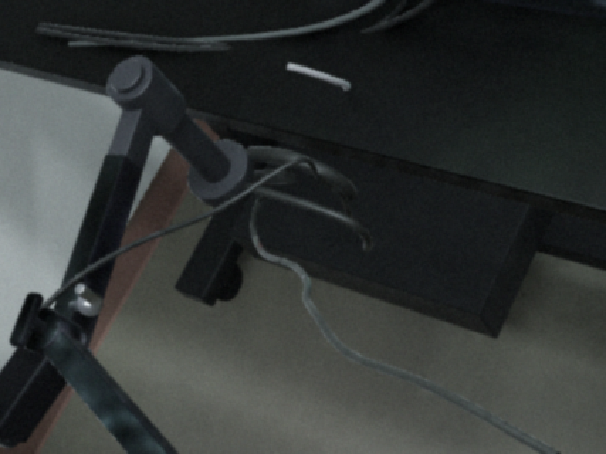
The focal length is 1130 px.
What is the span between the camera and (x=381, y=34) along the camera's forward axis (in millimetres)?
925

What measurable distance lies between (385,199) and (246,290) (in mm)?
410

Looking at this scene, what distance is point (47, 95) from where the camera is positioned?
6.026 ft

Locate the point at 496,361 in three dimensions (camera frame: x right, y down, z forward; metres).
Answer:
(0.297, 0.207, 1.747)

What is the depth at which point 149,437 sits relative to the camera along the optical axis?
640mm

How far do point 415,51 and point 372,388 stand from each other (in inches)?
39.23

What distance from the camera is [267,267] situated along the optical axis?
2010 millimetres

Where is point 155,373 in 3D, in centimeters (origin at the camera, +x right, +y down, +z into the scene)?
(-26.2, 26.1, 200.6)

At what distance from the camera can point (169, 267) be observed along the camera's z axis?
2104mm

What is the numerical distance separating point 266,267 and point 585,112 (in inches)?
48.86

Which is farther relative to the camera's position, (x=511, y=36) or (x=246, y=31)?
(x=246, y=31)

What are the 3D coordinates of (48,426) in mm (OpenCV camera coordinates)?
(-460, 361, 2042)

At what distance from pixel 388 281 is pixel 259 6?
70.8 centimetres

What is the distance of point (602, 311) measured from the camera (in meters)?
1.71

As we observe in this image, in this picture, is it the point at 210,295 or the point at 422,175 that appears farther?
the point at 210,295

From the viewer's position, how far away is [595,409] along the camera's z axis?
1.65m

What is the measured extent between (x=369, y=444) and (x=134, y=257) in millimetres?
607

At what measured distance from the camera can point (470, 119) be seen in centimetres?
84.8

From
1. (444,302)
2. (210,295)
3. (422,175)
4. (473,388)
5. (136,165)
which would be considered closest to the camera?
(136,165)

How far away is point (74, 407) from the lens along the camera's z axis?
6.715 ft

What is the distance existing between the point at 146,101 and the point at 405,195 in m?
0.92

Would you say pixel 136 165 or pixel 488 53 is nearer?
pixel 136 165

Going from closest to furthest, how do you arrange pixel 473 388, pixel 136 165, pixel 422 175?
pixel 136 165
pixel 422 175
pixel 473 388
